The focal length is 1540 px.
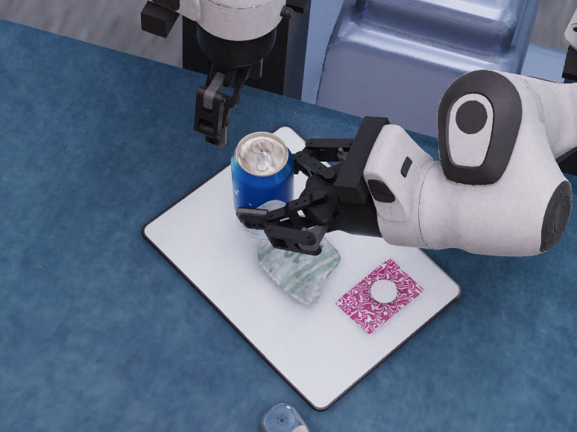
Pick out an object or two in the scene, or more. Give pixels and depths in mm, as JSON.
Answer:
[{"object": "correction tape dispenser", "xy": [274, 424], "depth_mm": 1613}]

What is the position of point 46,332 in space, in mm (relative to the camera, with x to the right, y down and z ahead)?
(-261, 126, 1671)

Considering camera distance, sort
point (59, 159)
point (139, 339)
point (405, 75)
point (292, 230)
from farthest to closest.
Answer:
point (405, 75), point (59, 159), point (139, 339), point (292, 230)

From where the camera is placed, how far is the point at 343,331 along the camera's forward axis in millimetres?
1687

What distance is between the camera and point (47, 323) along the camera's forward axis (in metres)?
1.68

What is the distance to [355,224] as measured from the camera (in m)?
1.55

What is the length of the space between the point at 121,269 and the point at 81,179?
0.422ft

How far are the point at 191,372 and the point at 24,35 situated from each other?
1.647ft

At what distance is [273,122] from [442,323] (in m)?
0.33

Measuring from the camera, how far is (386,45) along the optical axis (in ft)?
6.46

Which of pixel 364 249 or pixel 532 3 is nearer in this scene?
pixel 364 249

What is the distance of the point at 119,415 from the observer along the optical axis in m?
1.62

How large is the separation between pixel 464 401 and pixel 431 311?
4.36 inches

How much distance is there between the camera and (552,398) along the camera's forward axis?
1.66 m

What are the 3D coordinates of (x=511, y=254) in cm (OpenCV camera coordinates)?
(21.5, 3.7, 148.4)

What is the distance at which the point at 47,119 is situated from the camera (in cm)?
182.2

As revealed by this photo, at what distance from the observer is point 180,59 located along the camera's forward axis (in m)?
2.81

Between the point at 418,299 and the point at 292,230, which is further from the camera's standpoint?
the point at 418,299
